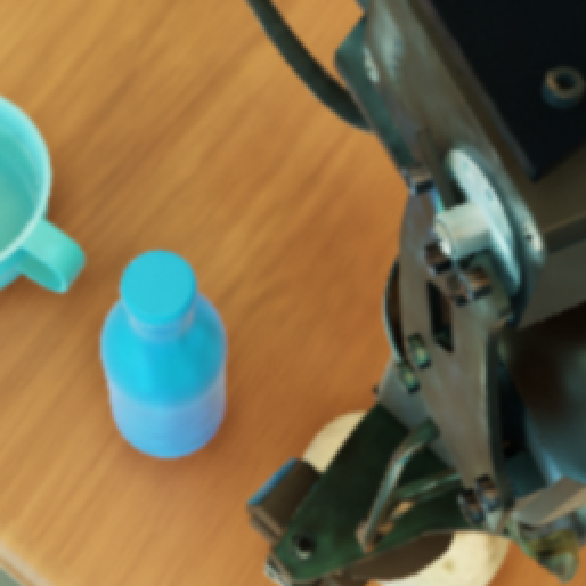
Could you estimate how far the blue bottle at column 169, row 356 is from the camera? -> 0.372 meters.
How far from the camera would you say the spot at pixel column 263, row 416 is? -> 0.450 meters.
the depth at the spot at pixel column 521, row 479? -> 0.224 meters.
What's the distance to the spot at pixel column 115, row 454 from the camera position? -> 0.444 meters.
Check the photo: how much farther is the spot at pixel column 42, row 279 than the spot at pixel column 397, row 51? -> 0.239 meters.
